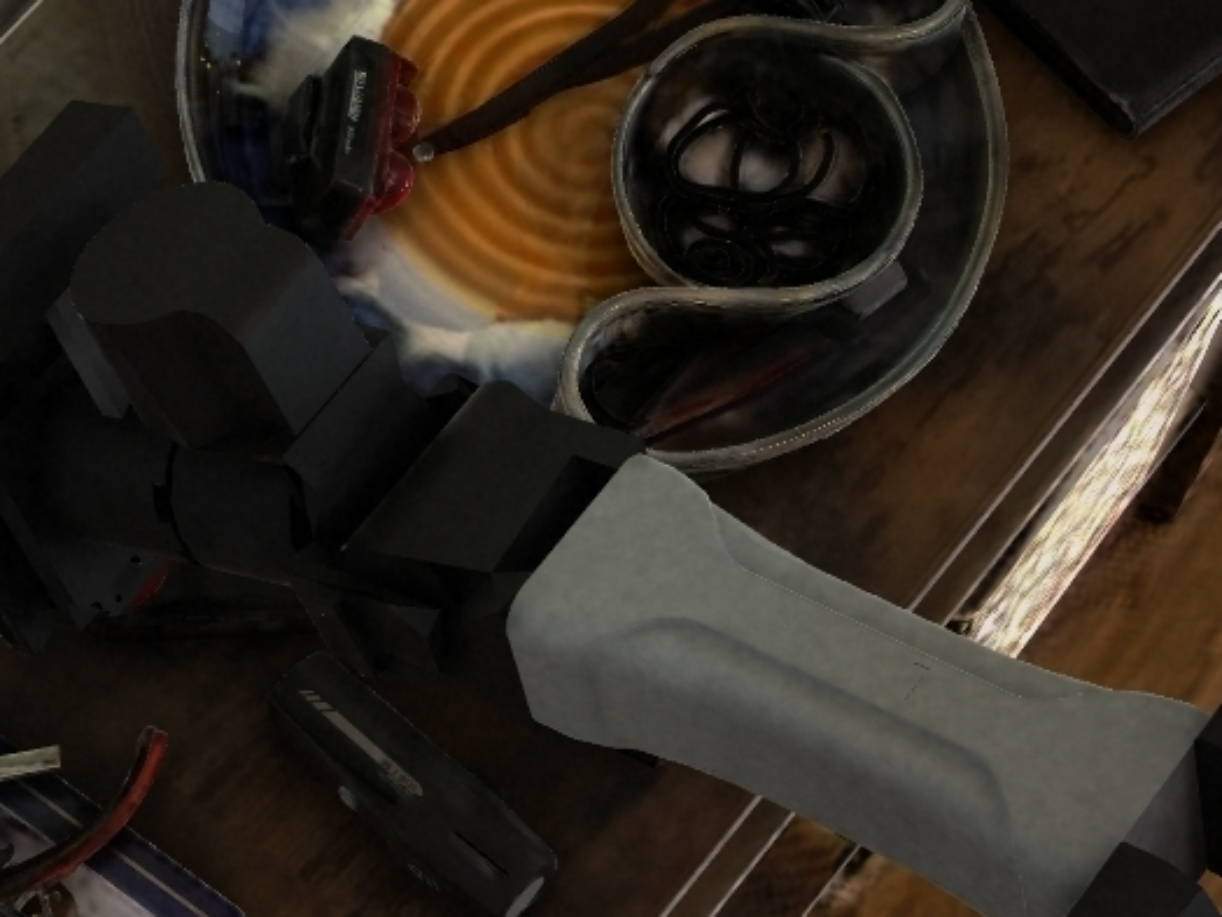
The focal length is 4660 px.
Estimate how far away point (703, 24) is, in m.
1.583
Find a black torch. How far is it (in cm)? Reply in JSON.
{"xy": [427, 794], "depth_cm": 143.1}
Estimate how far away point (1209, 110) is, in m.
1.601
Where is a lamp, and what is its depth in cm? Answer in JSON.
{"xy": [325, 148], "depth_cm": 151.1}
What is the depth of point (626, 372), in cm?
151.1
